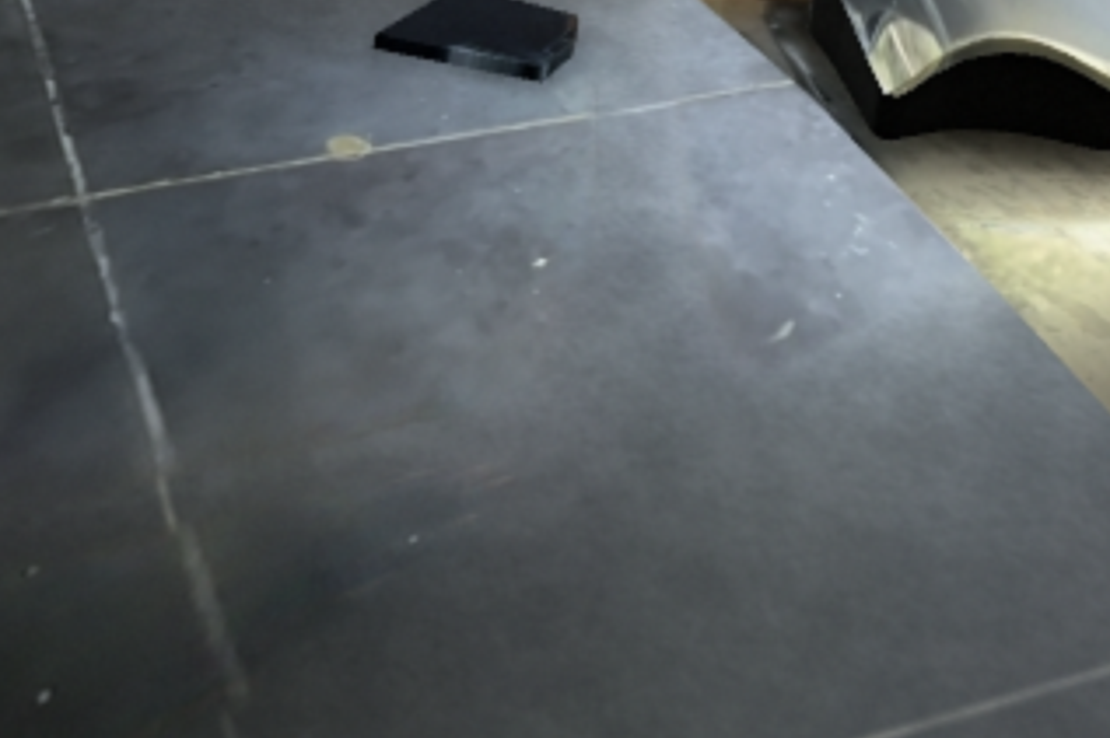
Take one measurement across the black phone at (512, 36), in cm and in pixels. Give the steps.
Physical span ≈ 10.7 cm
Endpoints: (407, 15), (573, 48)
Span in the image = √((573 − 407)² + (48 − 15)²) = 169 px
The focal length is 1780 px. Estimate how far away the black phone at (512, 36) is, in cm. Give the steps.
Depth = focal length × physical span ÷ span in the image = 1780 × 10.7 ÷ 169 = 112.7 cm
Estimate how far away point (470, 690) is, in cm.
67.9
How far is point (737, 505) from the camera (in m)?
0.77
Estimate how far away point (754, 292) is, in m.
0.89
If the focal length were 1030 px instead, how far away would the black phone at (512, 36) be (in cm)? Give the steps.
Depth = focal length × physical span ÷ span in the image = 1030 × 10.7 ÷ 169 = 65.2 cm
